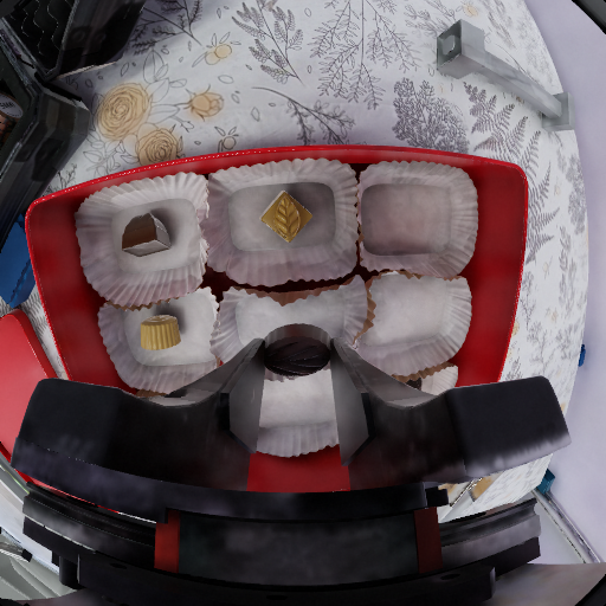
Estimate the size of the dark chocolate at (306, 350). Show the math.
Physical size ≈ 3.2 cm
Endpoints: (264, 350), (330, 350)
Size in the image = 330 - 264 = 66 px
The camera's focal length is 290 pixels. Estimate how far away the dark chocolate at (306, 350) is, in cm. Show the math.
Depth = focal length · physical size / size in the image = 290 · 3.2 / 66 = 14.1 cm
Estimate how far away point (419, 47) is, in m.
0.135
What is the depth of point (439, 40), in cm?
13.2
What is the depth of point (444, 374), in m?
0.209
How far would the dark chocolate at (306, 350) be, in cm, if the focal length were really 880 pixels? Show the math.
Depth = focal length · physical size / size in the image = 880 · 3.2 / 66 = 42.7 cm
